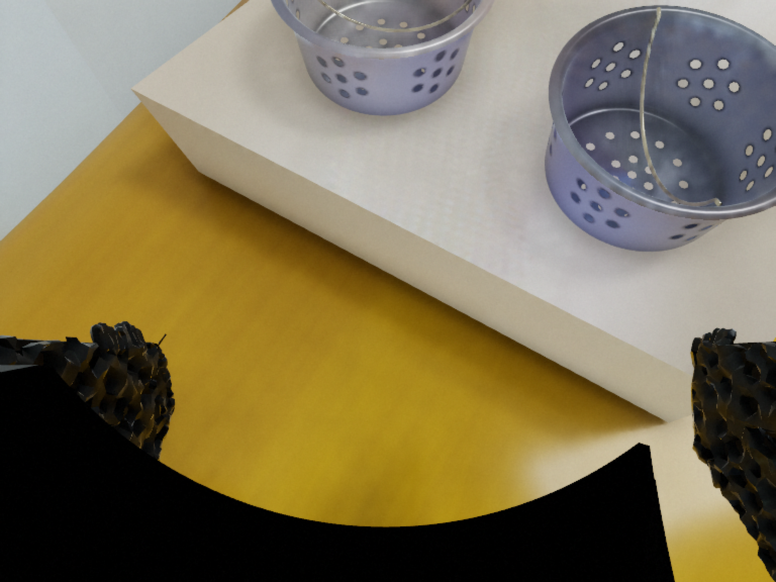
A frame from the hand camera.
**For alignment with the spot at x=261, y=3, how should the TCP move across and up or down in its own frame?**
Left: 5.7 centimetres / up: 9.6 centimetres

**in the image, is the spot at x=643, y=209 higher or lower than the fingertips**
Higher

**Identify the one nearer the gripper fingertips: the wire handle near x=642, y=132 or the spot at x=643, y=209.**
The spot at x=643, y=209

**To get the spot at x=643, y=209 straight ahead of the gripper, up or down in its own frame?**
Up

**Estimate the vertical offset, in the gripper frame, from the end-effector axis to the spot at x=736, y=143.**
Up: 4.1 centimetres

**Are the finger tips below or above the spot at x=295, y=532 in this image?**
Above

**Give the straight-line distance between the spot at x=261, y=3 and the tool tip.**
Approx. 18.7 centimetres

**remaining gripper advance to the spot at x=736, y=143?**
Approx. 9.4 centimetres

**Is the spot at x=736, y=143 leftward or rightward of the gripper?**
Right

